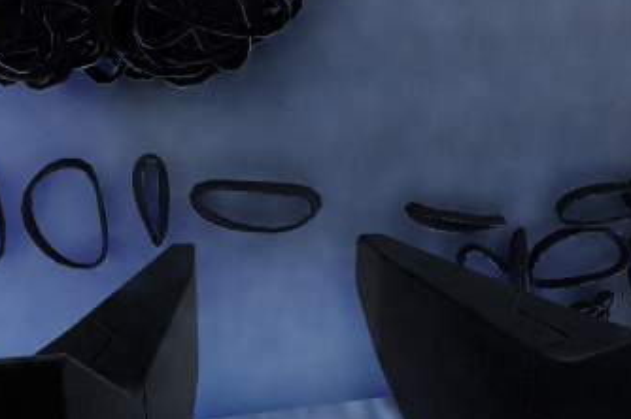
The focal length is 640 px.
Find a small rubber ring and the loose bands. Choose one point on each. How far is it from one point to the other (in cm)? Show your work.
Small rubber ring: at (316, 201), depth: about 12.4 cm
Loose bands: at (516, 278), depth: about 13.0 cm
Gap in the image plane: about 4.4 cm
Depth gap = 13.0 - 12.4 = 0.6 cm
Distance = sqrt(gap in the image plane^2 + depth gap^2) = sqrt(4.4^2 + 0.6^2) = 4.4 cm
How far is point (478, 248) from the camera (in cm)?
12.9
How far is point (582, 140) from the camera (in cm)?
12.8
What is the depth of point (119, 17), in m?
0.10
